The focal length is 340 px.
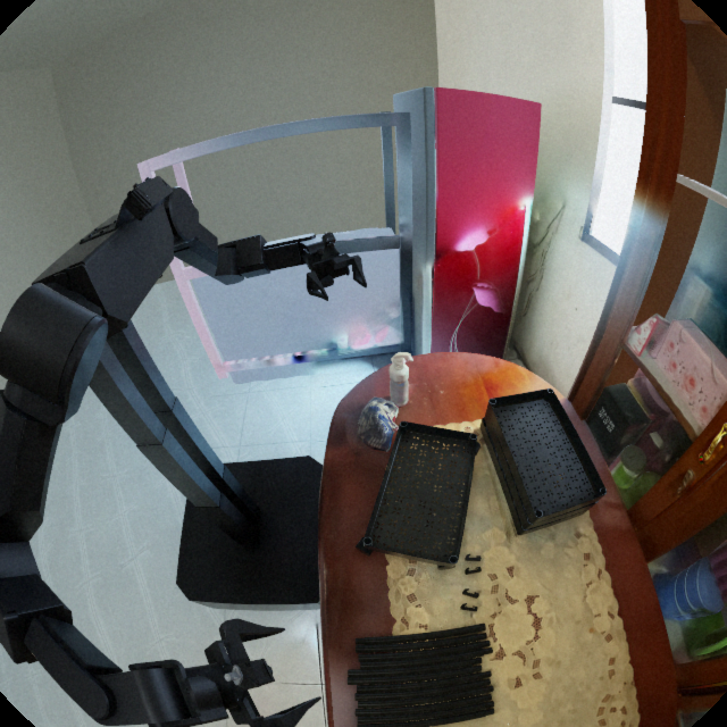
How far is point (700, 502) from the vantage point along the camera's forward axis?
37.4 cm

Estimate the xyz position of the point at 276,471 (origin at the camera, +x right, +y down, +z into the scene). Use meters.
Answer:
(-0.354, 0.442, 1.297)

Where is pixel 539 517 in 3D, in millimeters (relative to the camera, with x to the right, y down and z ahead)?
(337, 296, 542)

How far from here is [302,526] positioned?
3.676 feet

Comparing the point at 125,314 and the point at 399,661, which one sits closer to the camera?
the point at 125,314

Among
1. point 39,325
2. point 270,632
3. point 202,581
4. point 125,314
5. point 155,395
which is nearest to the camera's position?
point 39,325

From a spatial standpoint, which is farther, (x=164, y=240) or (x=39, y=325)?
(x=164, y=240)

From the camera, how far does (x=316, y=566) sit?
3.303 feet

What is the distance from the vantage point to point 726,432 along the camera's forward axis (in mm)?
323

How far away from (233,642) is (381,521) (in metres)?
0.435

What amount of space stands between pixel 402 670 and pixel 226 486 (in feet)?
2.382

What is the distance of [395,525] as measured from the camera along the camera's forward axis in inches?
25.31

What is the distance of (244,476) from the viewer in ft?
4.212

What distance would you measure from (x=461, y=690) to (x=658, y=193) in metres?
1.000

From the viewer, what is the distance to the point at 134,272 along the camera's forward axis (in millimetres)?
399

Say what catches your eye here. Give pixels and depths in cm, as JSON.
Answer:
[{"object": "glass cabinet door", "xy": [652, 233], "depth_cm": 46.5}, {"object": "black leg", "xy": [375, 695], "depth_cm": 39.4}, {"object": "black tray", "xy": [464, 440], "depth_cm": 77.9}]

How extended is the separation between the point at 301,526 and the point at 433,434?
26.09 inches

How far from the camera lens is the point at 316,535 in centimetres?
109.3
